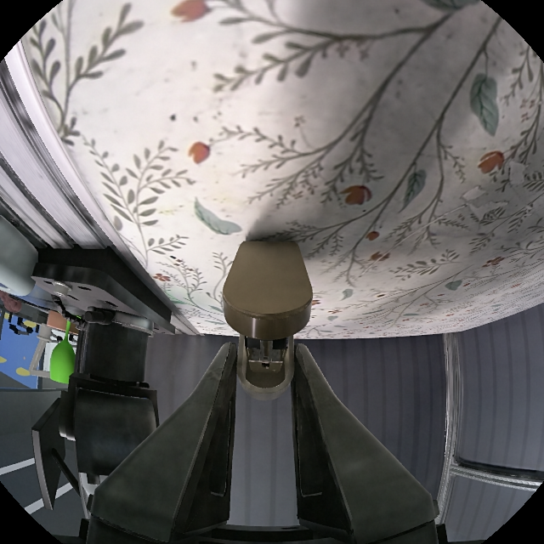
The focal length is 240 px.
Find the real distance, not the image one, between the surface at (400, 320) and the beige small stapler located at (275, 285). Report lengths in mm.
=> Close to 298mm.
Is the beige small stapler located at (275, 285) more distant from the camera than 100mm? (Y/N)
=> N.
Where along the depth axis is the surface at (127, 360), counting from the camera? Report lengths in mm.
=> About 162mm from the camera.
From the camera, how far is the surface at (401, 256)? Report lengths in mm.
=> Roughly 124mm from the viewpoint.
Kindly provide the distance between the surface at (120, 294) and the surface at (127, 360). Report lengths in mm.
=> approx 68mm
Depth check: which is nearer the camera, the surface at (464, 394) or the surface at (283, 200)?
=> The closer one is the surface at (283, 200).
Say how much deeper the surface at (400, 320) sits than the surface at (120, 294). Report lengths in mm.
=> 164mm.
